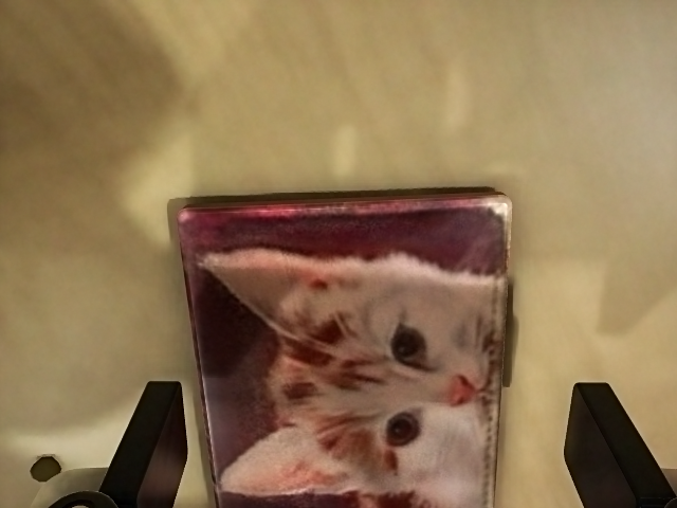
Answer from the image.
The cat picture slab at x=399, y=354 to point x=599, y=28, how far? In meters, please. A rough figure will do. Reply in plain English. About 0.09 m, straight-line.
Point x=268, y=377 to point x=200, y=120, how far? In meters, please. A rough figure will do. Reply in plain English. About 0.06 m, straight-line.
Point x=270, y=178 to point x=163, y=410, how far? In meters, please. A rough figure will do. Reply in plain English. About 0.06 m, straight-line.
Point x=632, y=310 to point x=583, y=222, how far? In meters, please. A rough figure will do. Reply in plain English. About 0.03 m, straight-line.
